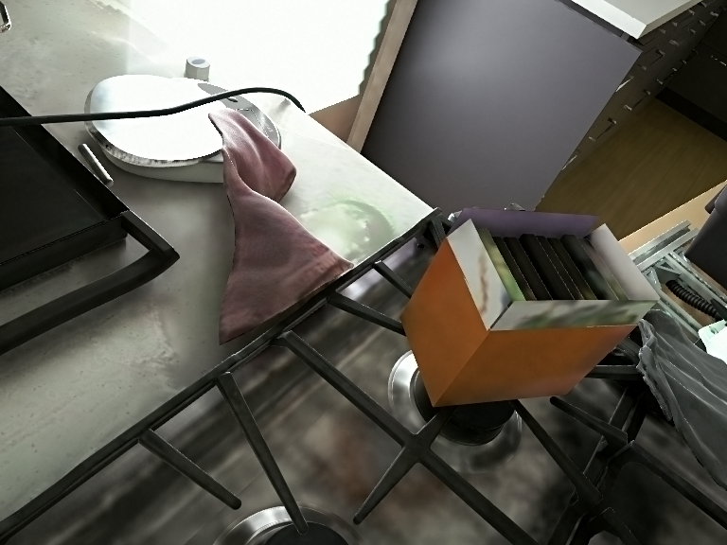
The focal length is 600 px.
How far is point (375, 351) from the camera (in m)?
0.584
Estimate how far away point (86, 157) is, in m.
0.559
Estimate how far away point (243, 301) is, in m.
0.483
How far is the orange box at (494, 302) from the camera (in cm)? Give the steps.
Physical size ≈ 19.4 cm
Edges: (403, 311), (653, 287)
Size in the image = √((653 - 403)² + (311 - 287)²) = 251 px
Depth = focal length × physical size / size in the image = 600 × 19.4 / 251 = 46.4 cm
